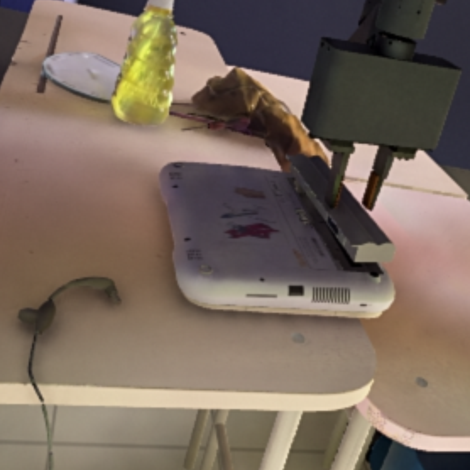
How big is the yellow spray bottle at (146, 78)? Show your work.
Real size ≈ 16.0 cm
Opposite edges: (135, 124), (164, 8)
Apparent size = √((164 − 135)² + (124 − 8)²) = 120 px
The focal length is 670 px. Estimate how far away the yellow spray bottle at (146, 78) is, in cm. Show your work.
Depth = focal length × real size ÷ apparent size = 670 × 16.0 ÷ 120 = 89.3 cm
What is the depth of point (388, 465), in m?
1.28
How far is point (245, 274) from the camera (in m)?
0.59
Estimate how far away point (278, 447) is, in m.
0.65
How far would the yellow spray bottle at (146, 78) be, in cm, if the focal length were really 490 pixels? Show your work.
Depth = focal length × real size ÷ apparent size = 490 × 16.0 ÷ 120 = 65.3 cm
